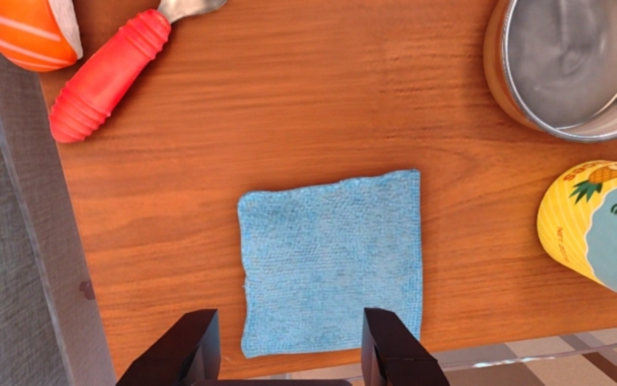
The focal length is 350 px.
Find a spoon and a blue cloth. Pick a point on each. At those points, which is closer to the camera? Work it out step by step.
Spoon: pixel (100, 97), depth ≈ 16.6 cm
Blue cloth: pixel (312, 261), depth ≈ 19.5 cm
Compare the depths: 16.6 < 19.5
Answer: spoon
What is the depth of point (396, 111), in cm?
18.9
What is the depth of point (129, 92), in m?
0.18
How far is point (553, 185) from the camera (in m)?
0.20
